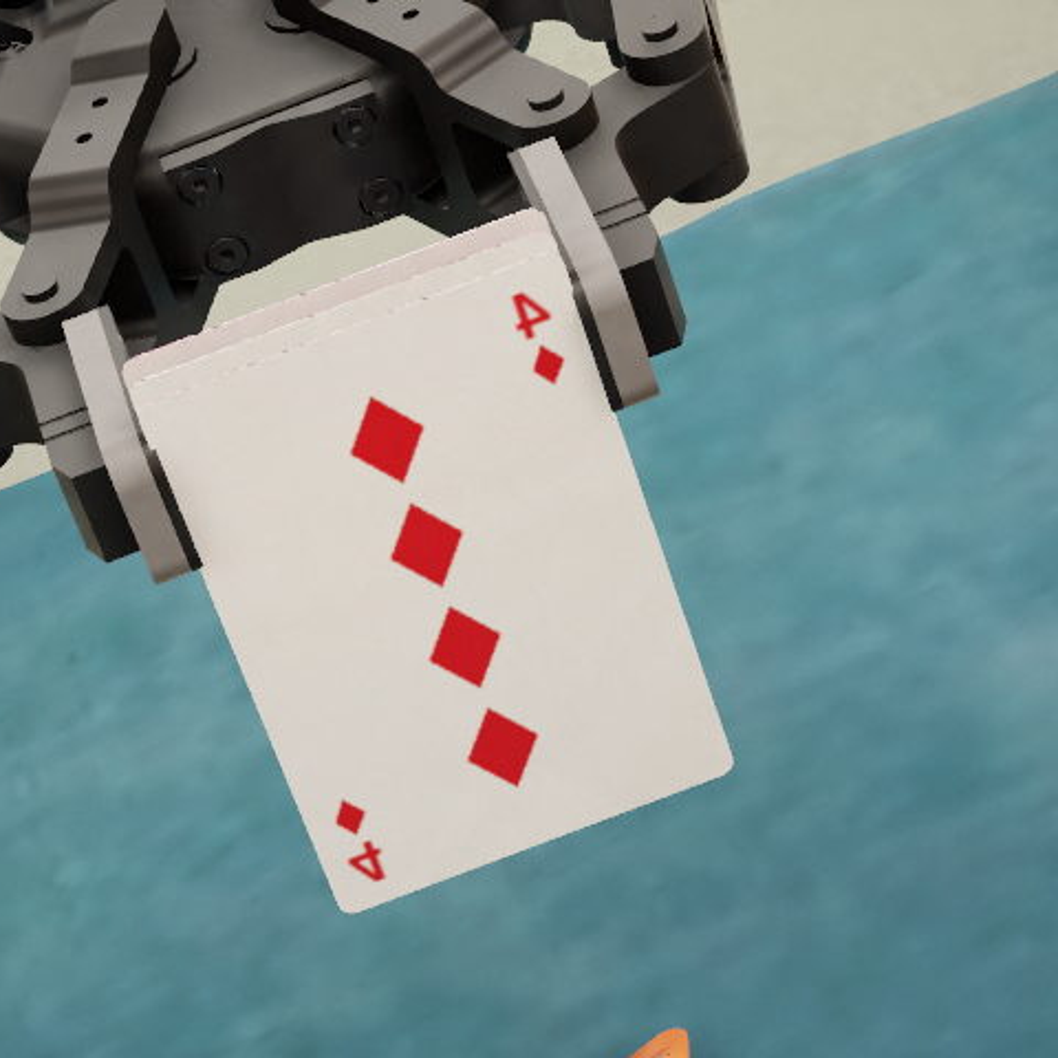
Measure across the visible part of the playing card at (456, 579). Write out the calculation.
Physical size ≈ 5.7 cm
Opposite edges: (238, 662), (647, 508)
Size in the image = √((647 − 238)² + (662 − 508)²) = 437 px
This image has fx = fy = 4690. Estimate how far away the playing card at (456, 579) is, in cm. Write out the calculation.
Depth = focal length × physical size / size in the image = 4690 × 5.7 / 437 = 61.2 cm
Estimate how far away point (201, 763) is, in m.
0.96
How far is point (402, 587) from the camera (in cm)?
60.9
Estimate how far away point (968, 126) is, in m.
1.06
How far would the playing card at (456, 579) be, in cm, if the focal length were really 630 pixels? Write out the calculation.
Depth = focal length × physical size / size in the image = 630 × 5.7 / 437 = 8.2 cm
